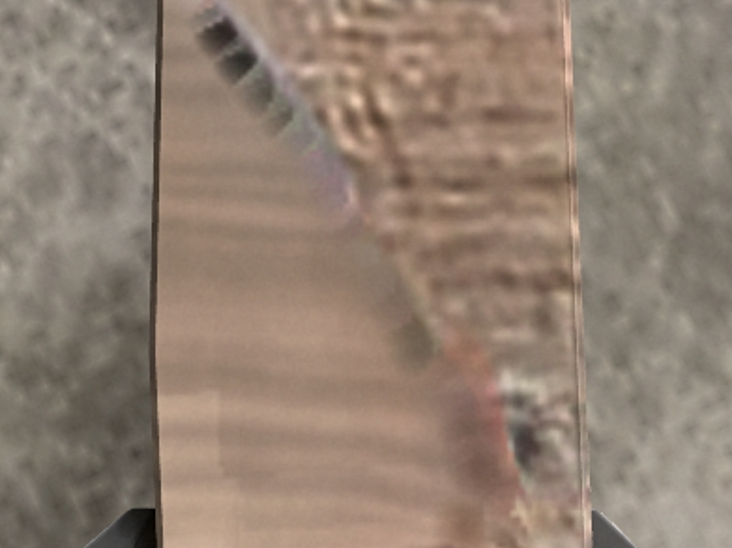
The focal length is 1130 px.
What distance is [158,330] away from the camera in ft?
0.33

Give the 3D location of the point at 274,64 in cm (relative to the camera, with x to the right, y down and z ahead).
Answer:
(-0.8, -1.9, 10.3)

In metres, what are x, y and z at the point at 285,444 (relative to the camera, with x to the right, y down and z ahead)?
(-0.007, 0.015, 0.100)

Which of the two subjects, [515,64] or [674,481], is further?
[674,481]

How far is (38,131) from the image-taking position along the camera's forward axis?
232mm

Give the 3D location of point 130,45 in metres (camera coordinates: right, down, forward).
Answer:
(-0.049, -0.047, 0.232)

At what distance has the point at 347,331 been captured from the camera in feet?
0.33

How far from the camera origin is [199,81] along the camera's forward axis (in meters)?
0.10

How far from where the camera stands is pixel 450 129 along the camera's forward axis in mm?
101

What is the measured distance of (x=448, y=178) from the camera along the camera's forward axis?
0.10m

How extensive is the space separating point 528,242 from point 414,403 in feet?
0.06

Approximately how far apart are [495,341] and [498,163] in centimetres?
1.6

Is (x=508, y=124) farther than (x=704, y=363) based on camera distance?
No

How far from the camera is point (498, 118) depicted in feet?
0.33

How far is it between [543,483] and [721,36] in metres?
0.16

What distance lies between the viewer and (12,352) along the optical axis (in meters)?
0.23

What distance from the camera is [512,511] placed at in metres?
0.10

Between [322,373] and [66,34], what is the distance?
15.6 cm

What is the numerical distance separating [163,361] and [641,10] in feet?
0.53
